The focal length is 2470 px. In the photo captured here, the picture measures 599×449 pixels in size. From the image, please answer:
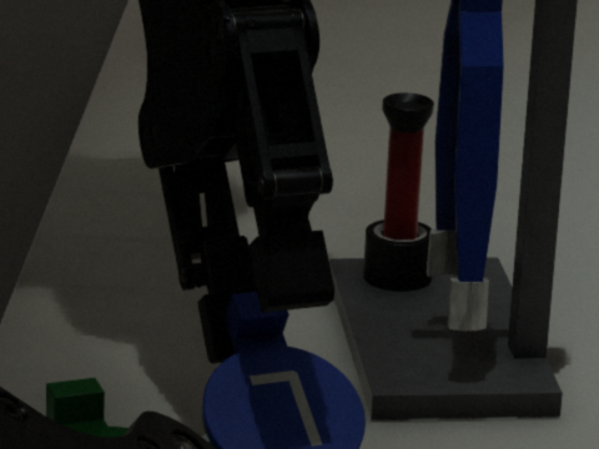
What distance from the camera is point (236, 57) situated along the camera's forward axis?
633mm

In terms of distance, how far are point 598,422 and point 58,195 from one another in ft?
0.775

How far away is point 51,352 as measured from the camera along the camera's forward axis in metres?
0.748

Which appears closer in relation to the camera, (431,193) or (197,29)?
(197,29)

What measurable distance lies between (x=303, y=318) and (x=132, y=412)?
8.5 centimetres

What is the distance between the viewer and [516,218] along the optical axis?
2.833 feet

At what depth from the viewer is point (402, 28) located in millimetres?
1061

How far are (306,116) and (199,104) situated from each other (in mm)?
36

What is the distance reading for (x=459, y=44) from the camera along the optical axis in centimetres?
69.1

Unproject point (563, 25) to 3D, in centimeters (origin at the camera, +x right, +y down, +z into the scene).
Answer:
(7.5, -5.6, 69.8)

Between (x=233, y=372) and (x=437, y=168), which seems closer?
(x=233, y=372)

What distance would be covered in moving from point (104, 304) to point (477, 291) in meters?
0.134

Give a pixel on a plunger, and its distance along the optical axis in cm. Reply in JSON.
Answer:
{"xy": [409, 137], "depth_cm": 76.7}

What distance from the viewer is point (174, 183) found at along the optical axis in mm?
700

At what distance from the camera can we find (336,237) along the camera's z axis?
0.841 metres

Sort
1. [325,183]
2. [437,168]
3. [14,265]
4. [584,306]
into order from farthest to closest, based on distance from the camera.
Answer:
[14,265] > [584,306] > [437,168] > [325,183]

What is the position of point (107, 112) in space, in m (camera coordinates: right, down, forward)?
(-0.073, -0.043, 0.947)

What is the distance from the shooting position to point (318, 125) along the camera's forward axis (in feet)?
2.067
